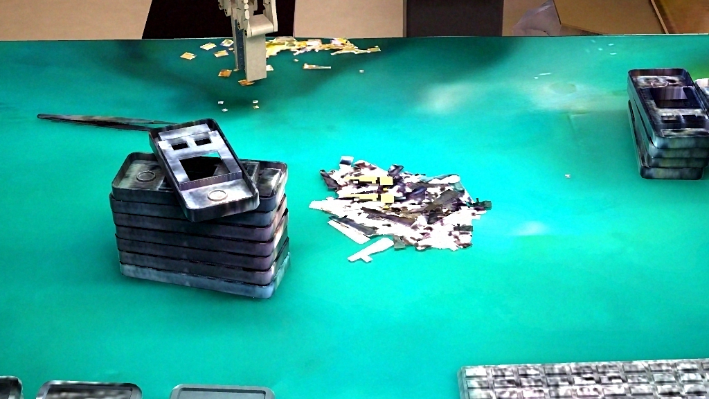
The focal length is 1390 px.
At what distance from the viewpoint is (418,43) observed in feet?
4.804

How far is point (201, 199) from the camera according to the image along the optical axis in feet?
3.396

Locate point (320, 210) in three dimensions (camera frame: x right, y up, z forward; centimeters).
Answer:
(-3.0, -0.9, 119.3)

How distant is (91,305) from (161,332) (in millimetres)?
68

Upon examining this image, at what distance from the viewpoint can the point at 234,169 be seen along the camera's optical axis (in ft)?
3.473

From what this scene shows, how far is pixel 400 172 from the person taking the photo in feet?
4.083

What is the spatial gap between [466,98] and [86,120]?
369 millimetres

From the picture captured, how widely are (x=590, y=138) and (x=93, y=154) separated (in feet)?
1.515

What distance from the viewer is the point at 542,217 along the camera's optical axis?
117.8 centimetres

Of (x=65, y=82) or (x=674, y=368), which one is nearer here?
(x=674, y=368)

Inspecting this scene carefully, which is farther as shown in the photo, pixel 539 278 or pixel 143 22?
pixel 143 22

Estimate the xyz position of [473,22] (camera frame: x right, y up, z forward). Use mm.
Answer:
(147, 219, 1716)

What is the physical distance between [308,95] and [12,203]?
0.318 metres

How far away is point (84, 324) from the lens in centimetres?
106.2

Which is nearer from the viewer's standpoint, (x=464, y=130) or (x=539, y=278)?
(x=539, y=278)

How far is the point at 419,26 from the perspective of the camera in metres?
1.718

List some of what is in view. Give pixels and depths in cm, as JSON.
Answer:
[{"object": "stack housing", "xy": [183, 253], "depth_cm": 108.5}, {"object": "dark rectangular housing", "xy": [195, 196], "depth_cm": 103.9}]

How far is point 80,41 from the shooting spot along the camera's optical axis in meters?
1.483
